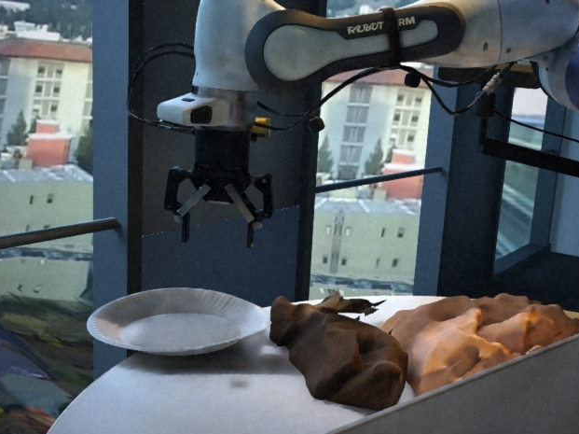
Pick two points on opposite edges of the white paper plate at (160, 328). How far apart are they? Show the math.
Real size: about 22.2 cm
Opposite edges: (87, 321), (270, 321)
Size in the image = 270 - 87 = 183 px
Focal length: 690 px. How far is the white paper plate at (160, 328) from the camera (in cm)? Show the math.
Distance from the camera = focal length * real size / size in the image = 690 * 22.2 / 183 = 83.7 cm
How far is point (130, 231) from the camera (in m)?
2.12
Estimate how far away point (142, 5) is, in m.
2.02
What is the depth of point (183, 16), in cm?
221.2
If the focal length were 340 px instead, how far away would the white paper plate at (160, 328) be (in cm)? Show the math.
Distance from the camera = focal length * real size / size in the image = 340 * 22.2 / 183 = 41.2 cm
